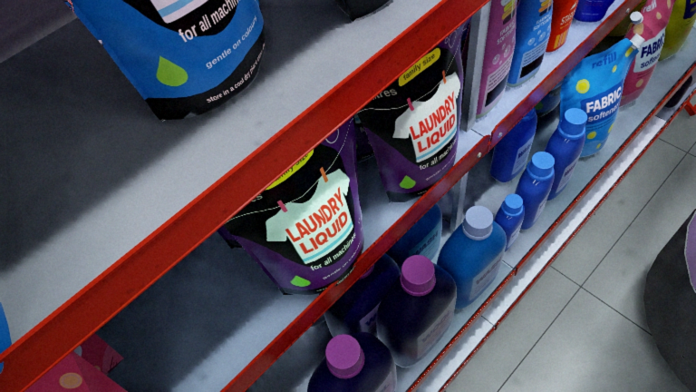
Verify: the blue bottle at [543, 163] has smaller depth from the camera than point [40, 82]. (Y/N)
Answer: N
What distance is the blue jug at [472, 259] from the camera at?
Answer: Approx. 89 centimeters
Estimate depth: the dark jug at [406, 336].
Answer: Approx. 85 centimeters
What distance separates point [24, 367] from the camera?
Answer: Approx. 38 centimeters
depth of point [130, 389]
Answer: Approx. 67 centimeters
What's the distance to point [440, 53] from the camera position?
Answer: Approx. 64 centimeters
